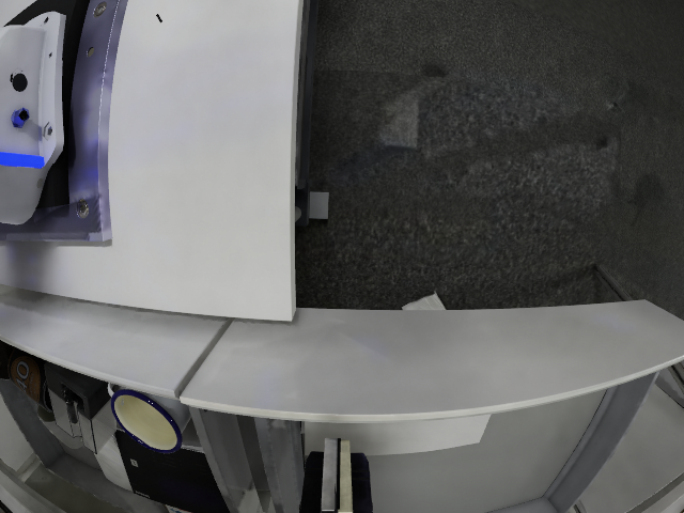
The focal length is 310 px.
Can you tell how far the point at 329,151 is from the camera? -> 92.3 centimeters
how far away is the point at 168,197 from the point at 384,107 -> 83.0 centimeters
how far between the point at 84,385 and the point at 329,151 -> 86.5 centimeters
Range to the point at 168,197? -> 22.4 centimeters
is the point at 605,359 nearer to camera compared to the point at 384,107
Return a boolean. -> true
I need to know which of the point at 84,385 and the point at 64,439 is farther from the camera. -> the point at 64,439
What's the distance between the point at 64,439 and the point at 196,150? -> 55.5 centimeters
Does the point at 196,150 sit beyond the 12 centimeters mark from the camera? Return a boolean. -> true
